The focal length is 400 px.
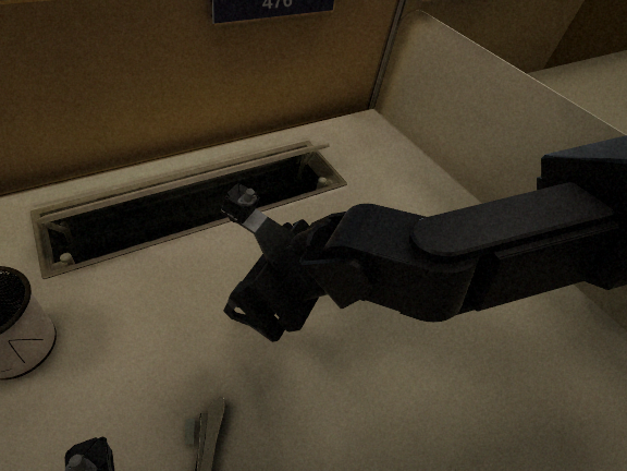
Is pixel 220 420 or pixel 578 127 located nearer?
pixel 220 420

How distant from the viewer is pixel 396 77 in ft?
2.69

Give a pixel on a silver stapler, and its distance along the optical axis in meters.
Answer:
(211, 421), 0.409 meters

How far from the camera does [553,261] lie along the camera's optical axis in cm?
31.4

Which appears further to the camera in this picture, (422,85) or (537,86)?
(422,85)

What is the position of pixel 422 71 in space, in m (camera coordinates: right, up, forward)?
(0.201, 0.304, 0.761)

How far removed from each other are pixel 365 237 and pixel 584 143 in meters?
0.43

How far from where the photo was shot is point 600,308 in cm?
61.8

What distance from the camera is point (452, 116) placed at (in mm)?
736

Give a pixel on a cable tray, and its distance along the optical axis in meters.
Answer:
(61, 229), 0.547 meters

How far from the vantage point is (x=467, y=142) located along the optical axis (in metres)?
0.72

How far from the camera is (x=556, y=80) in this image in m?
1.13

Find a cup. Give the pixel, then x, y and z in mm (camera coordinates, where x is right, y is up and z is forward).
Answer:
[26, 337], at (-301, -107, 392)

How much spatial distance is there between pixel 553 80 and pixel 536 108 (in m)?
0.65

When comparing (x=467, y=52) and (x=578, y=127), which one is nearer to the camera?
(x=578, y=127)

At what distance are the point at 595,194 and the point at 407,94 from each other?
1.774 feet

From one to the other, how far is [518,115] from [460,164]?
0.445ft

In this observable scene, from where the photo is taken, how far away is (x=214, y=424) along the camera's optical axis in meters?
0.41

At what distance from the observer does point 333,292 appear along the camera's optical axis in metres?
0.33

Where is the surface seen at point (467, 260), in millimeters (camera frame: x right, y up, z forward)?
(108, -17, 293)
